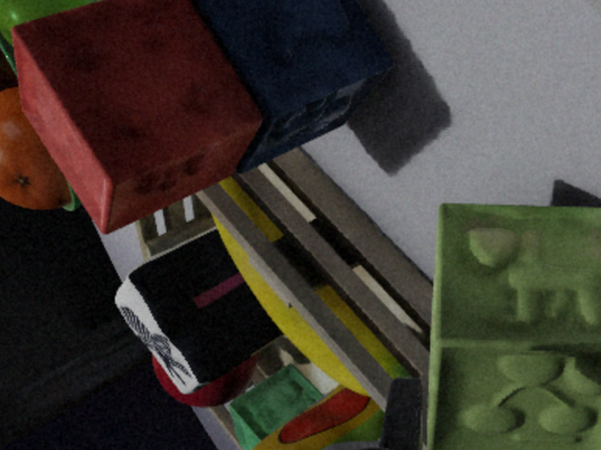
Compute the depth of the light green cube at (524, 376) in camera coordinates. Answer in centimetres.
17.1 cm.
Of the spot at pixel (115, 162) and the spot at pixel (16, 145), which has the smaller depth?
The spot at pixel (115, 162).
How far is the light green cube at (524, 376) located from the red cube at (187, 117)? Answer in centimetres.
13.0 cm.
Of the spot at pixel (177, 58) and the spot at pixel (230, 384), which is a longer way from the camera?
The spot at pixel (230, 384).
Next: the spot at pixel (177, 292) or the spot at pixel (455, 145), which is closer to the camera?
The spot at pixel (455, 145).
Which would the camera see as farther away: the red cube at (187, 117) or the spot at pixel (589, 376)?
The red cube at (187, 117).
